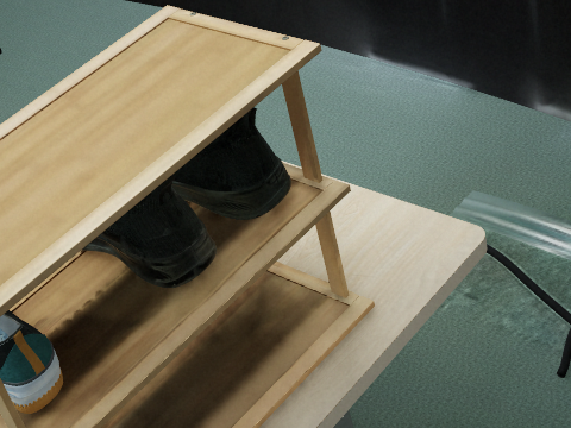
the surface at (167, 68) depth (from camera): 122 centimetres
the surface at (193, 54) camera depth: 123 centimetres
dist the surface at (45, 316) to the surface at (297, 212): 30 centimetres
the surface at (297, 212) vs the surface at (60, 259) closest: The surface at (60, 259)
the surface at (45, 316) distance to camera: 124 centimetres
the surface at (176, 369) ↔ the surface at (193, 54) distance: 39 centimetres
